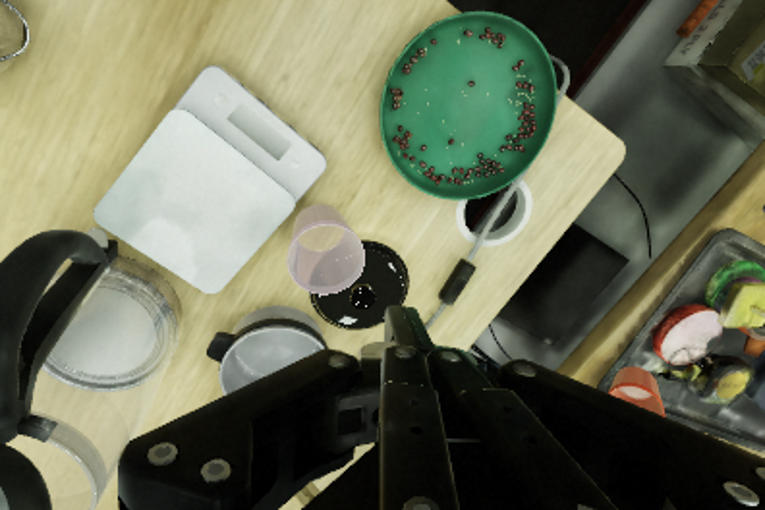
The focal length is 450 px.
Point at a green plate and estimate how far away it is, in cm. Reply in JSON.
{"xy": [447, 78], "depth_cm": 45.6}
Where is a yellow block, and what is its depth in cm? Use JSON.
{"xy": [744, 306], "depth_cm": 67.5}
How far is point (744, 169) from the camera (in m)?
0.669
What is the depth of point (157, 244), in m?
0.457
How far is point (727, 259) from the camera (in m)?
0.695
